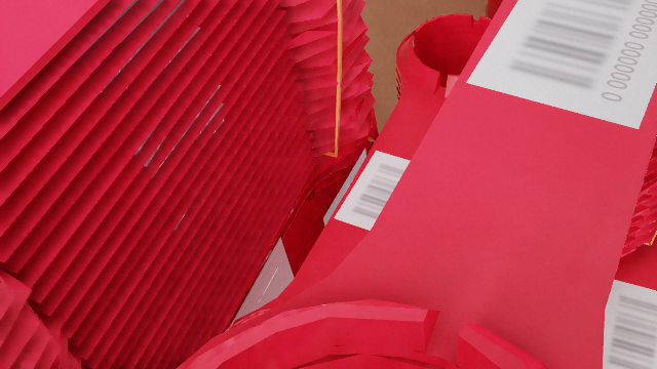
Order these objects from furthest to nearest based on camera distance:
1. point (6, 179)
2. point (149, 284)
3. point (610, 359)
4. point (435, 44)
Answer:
point (435, 44)
point (610, 359)
point (149, 284)
point (6, 179)

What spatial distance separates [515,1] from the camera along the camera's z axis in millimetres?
85

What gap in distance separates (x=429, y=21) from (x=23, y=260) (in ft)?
0.501

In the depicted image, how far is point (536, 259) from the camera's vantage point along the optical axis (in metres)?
0.061

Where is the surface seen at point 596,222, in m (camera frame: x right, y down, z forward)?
(0.023, 0.003, 0.063)

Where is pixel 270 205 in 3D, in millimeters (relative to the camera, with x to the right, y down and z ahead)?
(-14, 5, 173)

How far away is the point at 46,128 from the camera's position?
0.333 feet

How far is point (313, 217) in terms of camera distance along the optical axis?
0.199 m

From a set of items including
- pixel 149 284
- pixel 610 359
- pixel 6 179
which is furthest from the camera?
pixel 610 359

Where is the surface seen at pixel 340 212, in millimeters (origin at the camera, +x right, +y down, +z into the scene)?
(3, 7, 181)

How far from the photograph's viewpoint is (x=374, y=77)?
409 millimetres

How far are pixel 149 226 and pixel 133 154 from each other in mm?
17

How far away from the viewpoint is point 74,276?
109 mm

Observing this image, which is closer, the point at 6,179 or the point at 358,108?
the point at 6,179

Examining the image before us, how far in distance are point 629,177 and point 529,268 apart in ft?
0.046

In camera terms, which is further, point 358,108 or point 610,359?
point 358,108

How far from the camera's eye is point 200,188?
0.137 m

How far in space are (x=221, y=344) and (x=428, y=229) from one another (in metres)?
0.020

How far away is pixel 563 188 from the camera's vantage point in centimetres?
6.6

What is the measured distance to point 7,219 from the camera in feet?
0.313

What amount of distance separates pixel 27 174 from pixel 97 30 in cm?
2.3

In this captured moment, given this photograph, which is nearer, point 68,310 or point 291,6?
point 68,310

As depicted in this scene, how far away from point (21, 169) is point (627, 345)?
123mm
